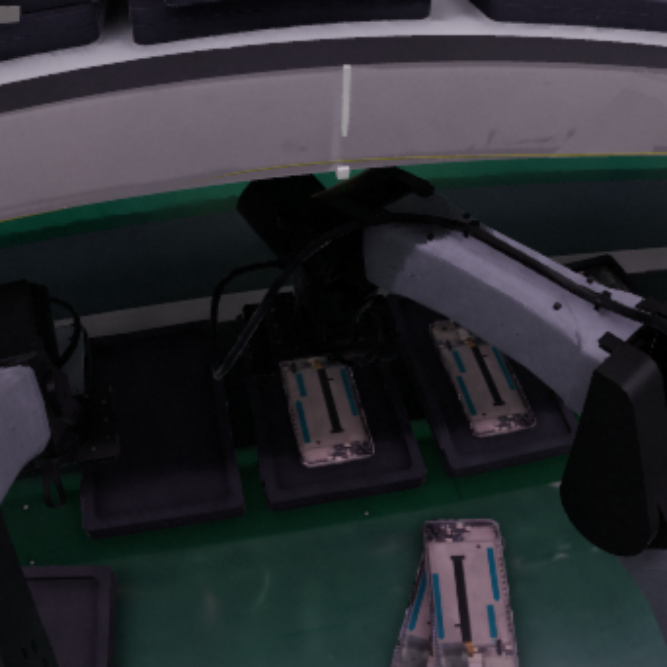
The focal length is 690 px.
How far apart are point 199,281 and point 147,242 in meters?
0.12

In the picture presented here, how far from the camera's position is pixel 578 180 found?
1.07m

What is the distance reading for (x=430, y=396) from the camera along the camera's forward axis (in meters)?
0.73

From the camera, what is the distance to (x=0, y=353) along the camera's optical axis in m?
0.45

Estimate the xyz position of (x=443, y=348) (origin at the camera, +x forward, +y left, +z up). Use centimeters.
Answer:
(78.9, -12.7, -1.6)

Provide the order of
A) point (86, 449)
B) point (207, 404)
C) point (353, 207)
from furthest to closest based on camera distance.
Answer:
point (207, 404)
point (86, 449)
point (353, 207)

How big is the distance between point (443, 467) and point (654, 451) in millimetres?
387

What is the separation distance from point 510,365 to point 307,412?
0.784 feet

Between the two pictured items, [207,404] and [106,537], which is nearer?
[106,537]

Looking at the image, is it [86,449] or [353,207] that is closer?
[353,207]

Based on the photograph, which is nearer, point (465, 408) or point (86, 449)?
point (86, 449)

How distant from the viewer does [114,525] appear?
24.23 inches

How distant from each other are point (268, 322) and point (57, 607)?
329 mm

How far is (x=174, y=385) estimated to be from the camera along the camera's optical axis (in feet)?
2.44

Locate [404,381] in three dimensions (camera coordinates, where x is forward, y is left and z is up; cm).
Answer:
(77.5, -8.0, -5.4)

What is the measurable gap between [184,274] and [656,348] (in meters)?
0.64

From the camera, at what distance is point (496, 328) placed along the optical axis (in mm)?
392

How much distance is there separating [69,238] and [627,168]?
0.92 meters

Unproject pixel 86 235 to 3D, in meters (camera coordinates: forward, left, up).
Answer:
(0.937, 0.351, 0.145)

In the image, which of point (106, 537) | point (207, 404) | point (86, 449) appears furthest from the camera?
point (207, 404)

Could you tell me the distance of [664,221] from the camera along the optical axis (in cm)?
101.4

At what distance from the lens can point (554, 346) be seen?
1.166 feet

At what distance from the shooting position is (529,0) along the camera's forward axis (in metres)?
0.35
